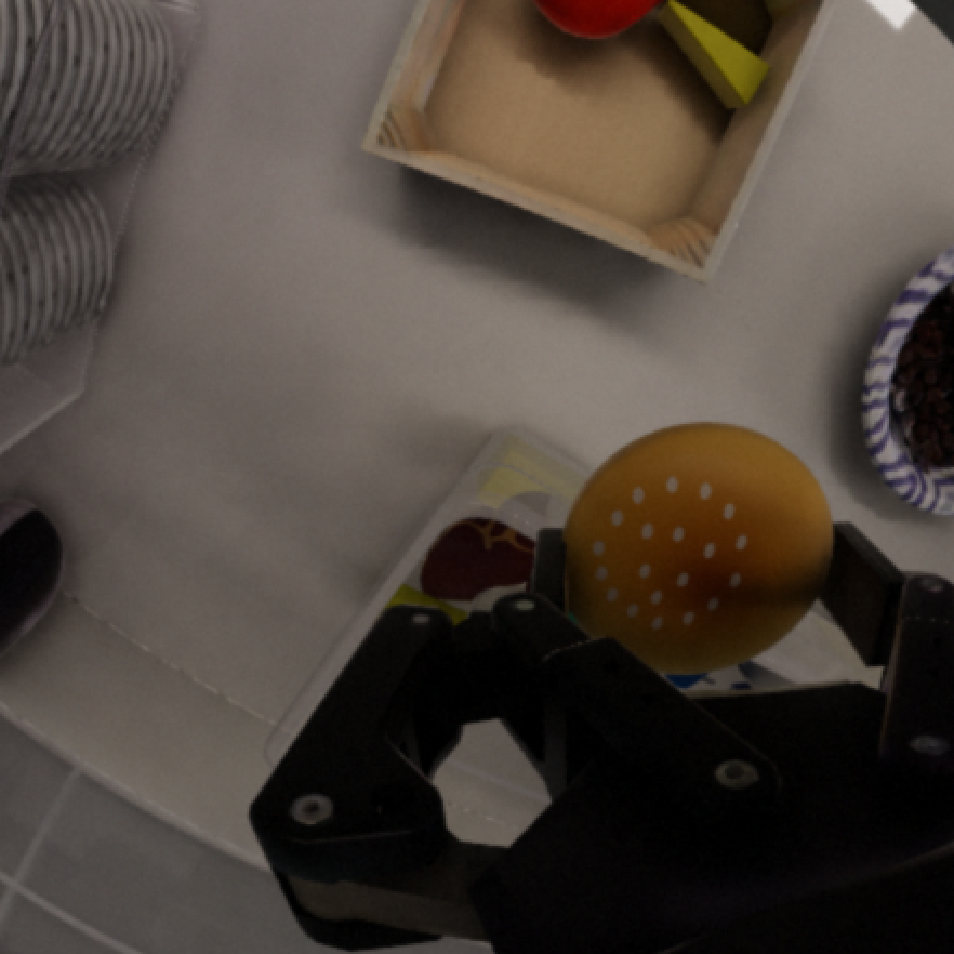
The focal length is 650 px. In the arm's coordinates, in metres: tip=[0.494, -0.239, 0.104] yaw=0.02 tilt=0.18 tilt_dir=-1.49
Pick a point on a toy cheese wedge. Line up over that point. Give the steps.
Toy cheese wedge: pixel (730, 63)
Spot straight below the gripper: (634, 362)
Error right in the picture ≈ 0.030 m
Error up in the picture ≈ 0.133 m
Picture right, in the arm's axes = (cos(yaw), sin(yaw)) = (cos(0.02), sin(0.02)) = (1.000, 0.020)
Picture up, in the arm's axes = (-sin(yaw), cos(yaw)) = (-0.020, 1.000)
Move = error right × picture right + error up × picture up = 0.030 × (1.000, 0.020) + 0.133 × (-0.020, 1.000) = (0.027, 0.134) m
New position = tip + move = (0.494, -0.239) + (0.027, 0.134) = (0.521, -0.105) m
Length of the move = √(0.027² + 0.134²) = 0.137 m
Lined up already (within 0.02 m)? 0.137 ≥ 0.02, so no
